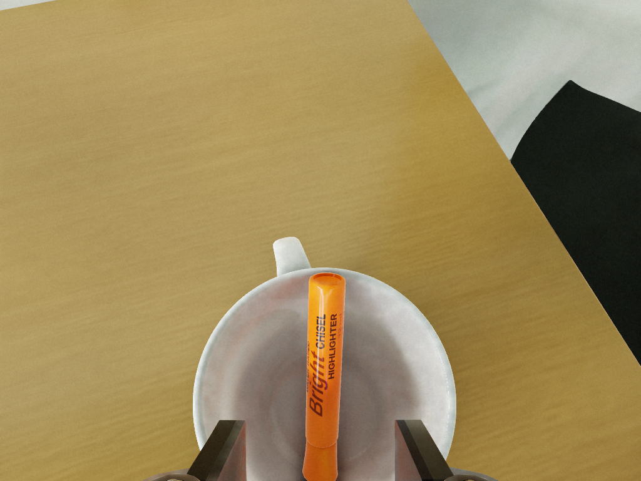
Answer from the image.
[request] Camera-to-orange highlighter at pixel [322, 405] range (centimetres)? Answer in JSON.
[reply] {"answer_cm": 23.1}
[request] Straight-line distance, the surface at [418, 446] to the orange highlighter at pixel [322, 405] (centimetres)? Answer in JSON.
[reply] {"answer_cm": 12.6}
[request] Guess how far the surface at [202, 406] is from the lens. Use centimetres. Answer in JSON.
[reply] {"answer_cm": 20.1}
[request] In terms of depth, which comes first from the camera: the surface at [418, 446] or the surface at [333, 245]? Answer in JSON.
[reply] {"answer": "surface at [418, 446]"}
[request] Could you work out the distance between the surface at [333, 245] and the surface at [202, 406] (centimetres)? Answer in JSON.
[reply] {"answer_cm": 16.8}
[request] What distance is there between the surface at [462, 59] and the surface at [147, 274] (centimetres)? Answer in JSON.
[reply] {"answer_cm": 63.2}
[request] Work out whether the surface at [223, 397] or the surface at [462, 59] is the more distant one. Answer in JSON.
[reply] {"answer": "surface at [462, 59]"}
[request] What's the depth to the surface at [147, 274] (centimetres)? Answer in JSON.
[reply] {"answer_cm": 32.8}
